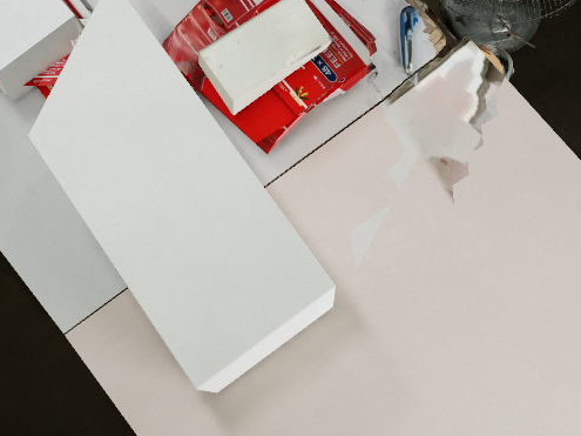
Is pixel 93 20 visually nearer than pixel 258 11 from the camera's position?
Yes

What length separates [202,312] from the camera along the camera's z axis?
5.344ft

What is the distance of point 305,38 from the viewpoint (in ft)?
6.141

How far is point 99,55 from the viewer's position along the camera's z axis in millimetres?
1689

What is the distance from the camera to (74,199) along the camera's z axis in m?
1.635

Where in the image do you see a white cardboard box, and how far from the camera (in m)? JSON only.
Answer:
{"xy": [285, 22], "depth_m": 1.873}

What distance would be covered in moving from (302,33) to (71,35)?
490 mm

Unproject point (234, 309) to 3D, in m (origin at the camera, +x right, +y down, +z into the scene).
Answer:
(-0.099, 0.159, 1.637)

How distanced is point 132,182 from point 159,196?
5.5cm

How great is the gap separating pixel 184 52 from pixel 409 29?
0.531m

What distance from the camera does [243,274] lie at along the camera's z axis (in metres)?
1.650

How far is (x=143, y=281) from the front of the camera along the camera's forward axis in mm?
1625

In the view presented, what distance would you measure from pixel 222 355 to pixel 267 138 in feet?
1.803

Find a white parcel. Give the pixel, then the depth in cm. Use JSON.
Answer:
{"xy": [21, 25], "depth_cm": 181.7}

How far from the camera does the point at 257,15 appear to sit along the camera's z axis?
6.130 ft

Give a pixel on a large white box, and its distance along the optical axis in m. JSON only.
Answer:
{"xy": [108, 122], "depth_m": 1.668}

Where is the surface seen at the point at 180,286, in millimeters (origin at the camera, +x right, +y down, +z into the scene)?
(-194, 119, 1632)

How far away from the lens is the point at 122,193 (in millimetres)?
1648
